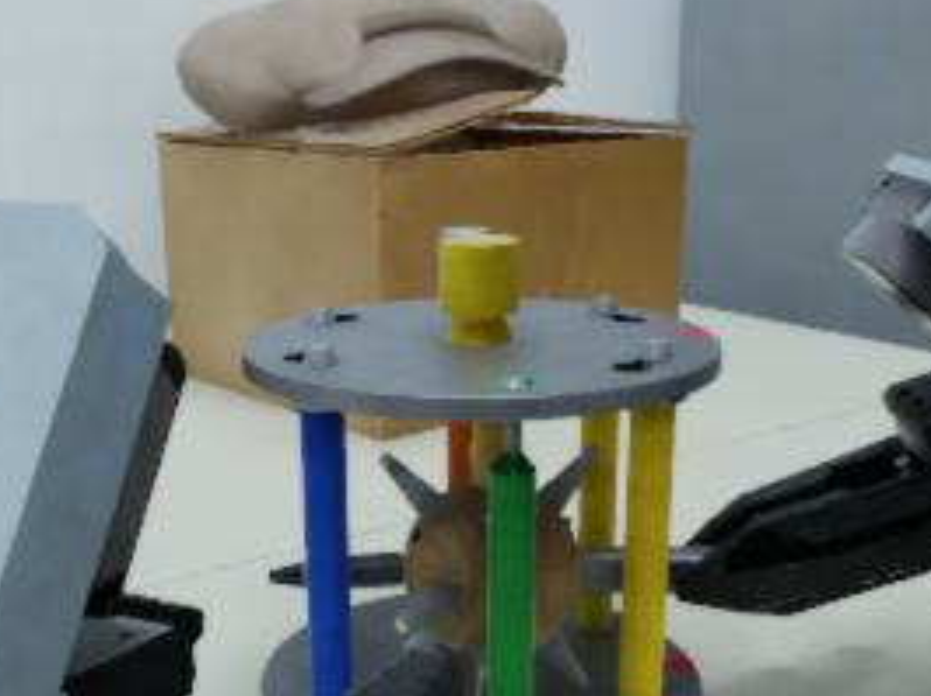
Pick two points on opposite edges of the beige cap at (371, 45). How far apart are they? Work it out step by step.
True size ≈ 22.8 cm
Endpoints: (178, 75), (555, 17)
Apparent size = √((555 - 178)² + (75 - 17)²) = 381 px
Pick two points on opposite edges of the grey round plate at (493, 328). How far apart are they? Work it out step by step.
True size ≈ 13.0 cm
Endpoints: (259, 328), (707, 328)
Apparent size = 707 - 259 = 448 px
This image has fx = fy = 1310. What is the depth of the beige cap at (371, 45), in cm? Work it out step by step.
Distance from the camera = focal length · true size / apparent size = 1310 · 22.8 / 381 = 78.4 cm
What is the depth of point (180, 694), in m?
0.18
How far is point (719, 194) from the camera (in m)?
1.10
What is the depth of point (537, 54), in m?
0.77
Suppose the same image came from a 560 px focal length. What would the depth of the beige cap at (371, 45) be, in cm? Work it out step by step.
Distance from the camera = focal length · true size / apparent size = 560 · 22.8 / 381 = 33.5 cm
